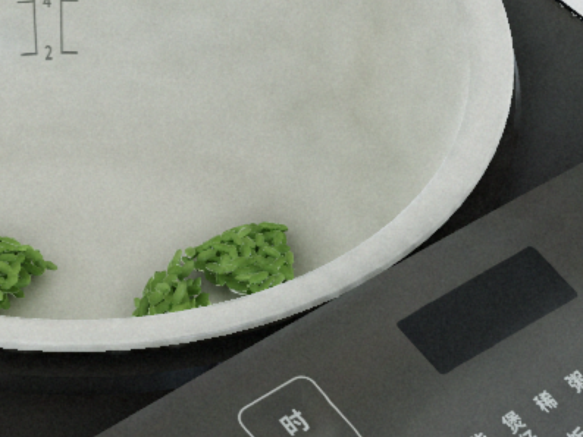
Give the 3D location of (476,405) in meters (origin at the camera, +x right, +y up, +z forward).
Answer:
(0.039, -0.039, 0.432)

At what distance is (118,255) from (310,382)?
21.9 cm

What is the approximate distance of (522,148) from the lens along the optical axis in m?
0.540

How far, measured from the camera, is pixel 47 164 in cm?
66.5

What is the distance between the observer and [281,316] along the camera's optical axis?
18.69 inches

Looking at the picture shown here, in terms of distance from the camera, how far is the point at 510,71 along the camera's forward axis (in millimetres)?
542

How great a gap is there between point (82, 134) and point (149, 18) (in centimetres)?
4.3

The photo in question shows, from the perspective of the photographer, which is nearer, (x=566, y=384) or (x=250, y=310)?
(x=566, y=384)

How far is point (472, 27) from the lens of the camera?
0.558m

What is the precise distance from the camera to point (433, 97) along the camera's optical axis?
59.2 cm

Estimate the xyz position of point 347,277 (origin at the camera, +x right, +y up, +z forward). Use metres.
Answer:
(0.013, -0.014, 0.484)

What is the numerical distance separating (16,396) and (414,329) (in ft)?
0.306

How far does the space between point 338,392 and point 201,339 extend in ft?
0.168

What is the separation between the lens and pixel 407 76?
61.0 cm

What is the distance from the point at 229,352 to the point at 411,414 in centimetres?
6.3

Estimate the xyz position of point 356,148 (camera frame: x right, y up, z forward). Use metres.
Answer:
(0.020, 0.022, 0.645)

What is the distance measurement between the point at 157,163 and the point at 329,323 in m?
0.239

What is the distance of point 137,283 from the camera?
63.1cm

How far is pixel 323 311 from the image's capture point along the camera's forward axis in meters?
0.440
